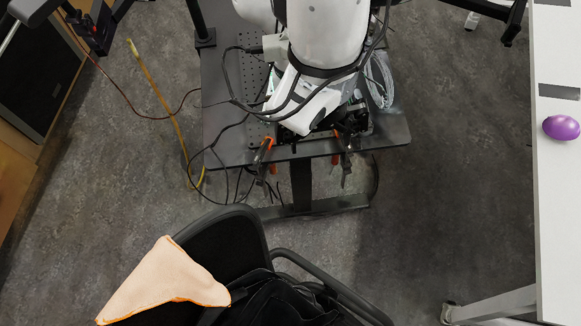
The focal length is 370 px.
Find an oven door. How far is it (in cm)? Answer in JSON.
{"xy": [8, 63], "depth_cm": 162.1}
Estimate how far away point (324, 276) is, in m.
0.984
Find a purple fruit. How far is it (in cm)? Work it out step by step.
Position in the image: (565, 133)
Endpoints: (561, 114), (561, 140)
Span in the image = 140 - 114 = 26 px
True span ≈ 6.5 cm
Depth = focal length * true span / span in the image = 370 * 6.5 / 26 = 92.5 cm
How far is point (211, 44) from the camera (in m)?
1.217
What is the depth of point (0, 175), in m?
1.695
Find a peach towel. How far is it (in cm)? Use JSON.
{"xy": [182, 279], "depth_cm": 75.5}
